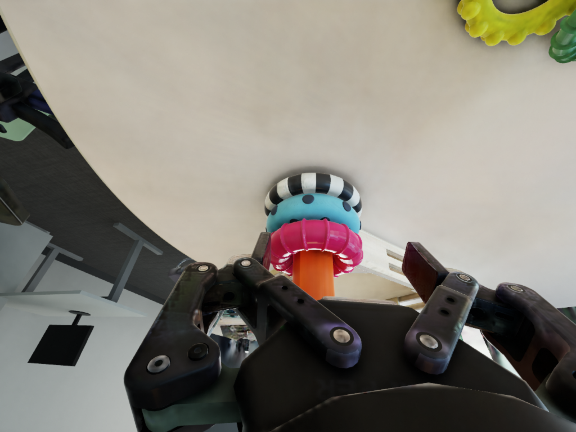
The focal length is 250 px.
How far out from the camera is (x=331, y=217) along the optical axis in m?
0.220

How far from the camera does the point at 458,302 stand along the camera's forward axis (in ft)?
0.295

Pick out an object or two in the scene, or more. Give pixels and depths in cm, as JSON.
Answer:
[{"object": "pink ring", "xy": [348, 258], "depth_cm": 22.2}, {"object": "yellow green ring", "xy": [484, 19], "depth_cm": 13.0}]

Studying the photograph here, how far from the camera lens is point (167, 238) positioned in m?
0.384

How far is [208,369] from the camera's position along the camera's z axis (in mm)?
67

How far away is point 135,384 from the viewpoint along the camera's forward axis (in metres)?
0.061

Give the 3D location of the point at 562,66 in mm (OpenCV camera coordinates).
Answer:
(173, -94, 155)

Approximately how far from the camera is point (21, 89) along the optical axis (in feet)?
0.954

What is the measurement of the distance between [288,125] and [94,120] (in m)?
0.167

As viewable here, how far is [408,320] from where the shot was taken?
0.290 ft

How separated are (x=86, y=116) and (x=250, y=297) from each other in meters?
0.217

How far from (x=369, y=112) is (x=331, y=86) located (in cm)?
3.7

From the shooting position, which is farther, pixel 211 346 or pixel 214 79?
pixel 214 79

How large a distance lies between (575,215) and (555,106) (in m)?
0.176

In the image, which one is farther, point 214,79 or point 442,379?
point 214,79

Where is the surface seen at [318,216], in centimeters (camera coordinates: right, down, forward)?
(2.7, 0.1, 21.9)

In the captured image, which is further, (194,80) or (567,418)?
(194,80)

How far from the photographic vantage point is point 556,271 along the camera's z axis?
0.385 meters
